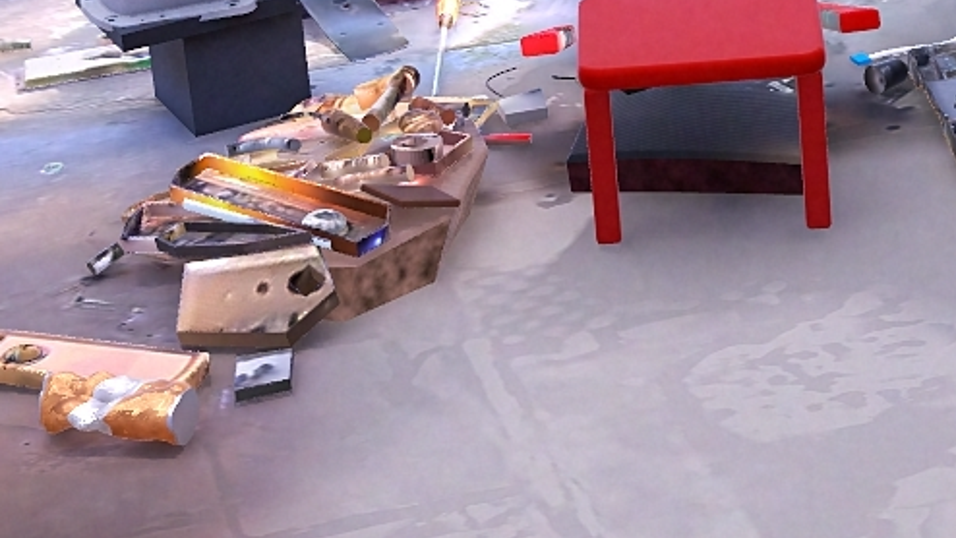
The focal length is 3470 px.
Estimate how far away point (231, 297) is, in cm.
339.5
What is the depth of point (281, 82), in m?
3.893
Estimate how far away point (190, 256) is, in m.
3.441
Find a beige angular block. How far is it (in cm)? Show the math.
Location: (231, 314)
Edges: (178, 311), (336, 291)
Size in pixels = sqrt((336 - 178)**2 + (311 - 291)**2) = 159 px
True size ~ 15.8 cm
Depth = focal length * true size / size in pixels = 3470 * 15.8 / 159 = 344.8 cm
